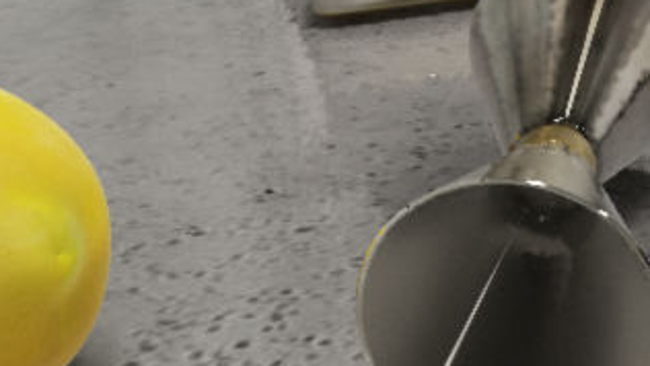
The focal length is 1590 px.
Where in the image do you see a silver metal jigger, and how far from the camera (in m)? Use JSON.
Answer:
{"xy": [511, 266], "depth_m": 0.244}

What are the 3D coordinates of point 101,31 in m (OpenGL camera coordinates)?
(-0.067, 0.046, -0.487)

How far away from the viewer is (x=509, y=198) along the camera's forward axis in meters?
0.251

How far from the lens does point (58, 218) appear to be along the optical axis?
0.223m

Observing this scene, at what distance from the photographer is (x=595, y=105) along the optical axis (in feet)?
0.855

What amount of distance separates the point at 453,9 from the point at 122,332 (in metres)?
0.201

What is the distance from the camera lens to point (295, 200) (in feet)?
1.068

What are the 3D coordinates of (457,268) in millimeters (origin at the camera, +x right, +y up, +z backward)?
(20, -13, -237)

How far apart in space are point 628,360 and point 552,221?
0.135ft

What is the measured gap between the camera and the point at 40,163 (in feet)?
0.745

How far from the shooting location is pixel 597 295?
232mm

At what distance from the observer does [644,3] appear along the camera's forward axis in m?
0.286

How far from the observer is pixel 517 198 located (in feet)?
0.828
